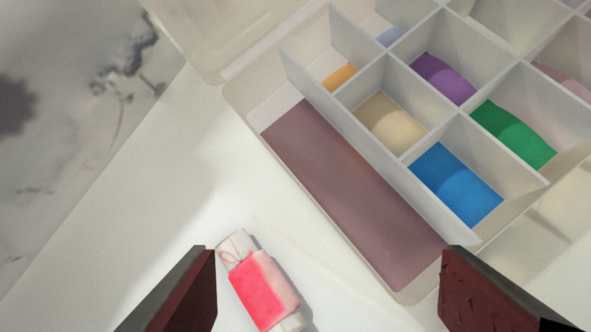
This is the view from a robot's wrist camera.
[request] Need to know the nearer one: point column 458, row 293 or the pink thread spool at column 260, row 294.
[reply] point column 458, row 293
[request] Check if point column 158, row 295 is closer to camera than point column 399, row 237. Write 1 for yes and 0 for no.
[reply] 1
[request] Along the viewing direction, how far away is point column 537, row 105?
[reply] roughly 0.125 m
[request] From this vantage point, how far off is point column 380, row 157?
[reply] roughly 0.127 m
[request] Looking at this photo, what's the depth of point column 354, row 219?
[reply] roughly 0.130 m
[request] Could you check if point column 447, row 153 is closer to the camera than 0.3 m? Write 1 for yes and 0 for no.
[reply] 1
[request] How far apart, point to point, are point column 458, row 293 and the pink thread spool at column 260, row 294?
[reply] roughly 0.080 m
